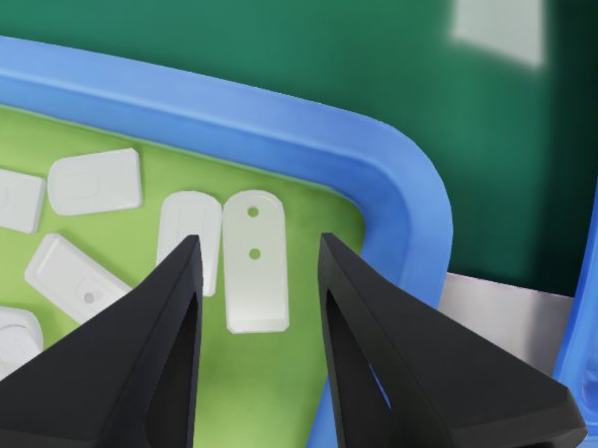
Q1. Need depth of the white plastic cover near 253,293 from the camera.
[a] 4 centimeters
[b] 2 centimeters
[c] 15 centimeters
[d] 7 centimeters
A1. [c]

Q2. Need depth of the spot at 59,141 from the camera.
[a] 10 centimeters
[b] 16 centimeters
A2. [b]

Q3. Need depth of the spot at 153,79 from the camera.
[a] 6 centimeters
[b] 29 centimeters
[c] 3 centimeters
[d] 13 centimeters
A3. [d]

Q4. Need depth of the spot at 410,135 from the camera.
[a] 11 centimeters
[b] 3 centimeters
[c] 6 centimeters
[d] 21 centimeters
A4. [d]

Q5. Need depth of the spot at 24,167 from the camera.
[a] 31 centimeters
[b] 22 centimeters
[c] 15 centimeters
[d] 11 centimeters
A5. [c]

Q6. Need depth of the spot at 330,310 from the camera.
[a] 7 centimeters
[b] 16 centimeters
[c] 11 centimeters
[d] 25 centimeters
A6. [c]

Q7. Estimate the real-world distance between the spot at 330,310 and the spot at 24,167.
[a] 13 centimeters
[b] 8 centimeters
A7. [a]

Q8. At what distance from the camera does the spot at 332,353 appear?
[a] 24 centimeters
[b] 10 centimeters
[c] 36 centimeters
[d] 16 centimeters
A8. [b]

